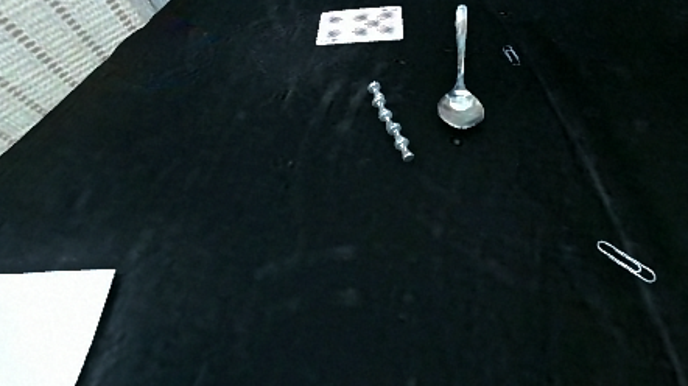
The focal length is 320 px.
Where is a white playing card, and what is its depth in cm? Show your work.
Pixel: (355, 25)
Edges: (319, 28), (401, 22)
Size in the image = sqrt((401 - 319)^2 + (28 - 22)^2) = 82 px
Physical size ≈ 8.5 cm
Distance from the camera = focal length * physical size / size in the image = 320 * 8.5 / 82 = 33.2 cm
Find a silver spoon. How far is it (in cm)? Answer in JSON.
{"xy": [453, 105], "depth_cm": 25.0}
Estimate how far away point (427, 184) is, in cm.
21.6
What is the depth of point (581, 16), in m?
0.29
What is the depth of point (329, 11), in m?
0.35
